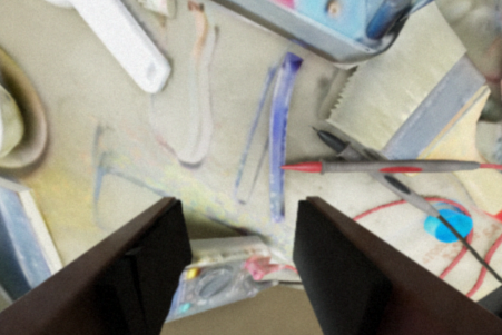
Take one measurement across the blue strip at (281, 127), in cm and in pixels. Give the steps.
Real span ≈ 14.5 cm
Opposite edges: (270, 222), (290, 52)
Span in the image = √((290 − 270)² + (222 − 52)²) = 171 px
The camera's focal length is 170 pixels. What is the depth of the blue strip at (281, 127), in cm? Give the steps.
Distance from the camera = focal length × real span ÷ span in the image = 170 × 14.5 ÷ 171 = 14.4 cm
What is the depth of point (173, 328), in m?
0.153
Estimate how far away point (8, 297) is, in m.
0.209
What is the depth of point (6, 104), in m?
0.148
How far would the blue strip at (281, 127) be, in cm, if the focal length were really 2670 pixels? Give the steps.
Distance from the camera = focal length × real span ÷ span in the image = 2670 × 14.5 ÷ 171 = 226.4 cm
